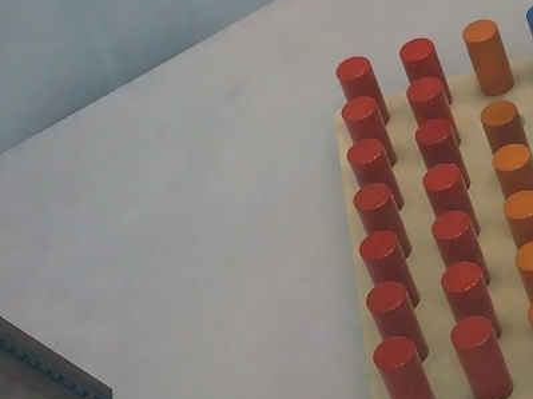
the orange peg located at column 485, row 36 long side - 0.031m
distant one of the orange peg located at column 485, row 36, the red peg located at column 484, row 359 - the orange peg
width across the orange peg located at column 485, row 36 - 0.014m
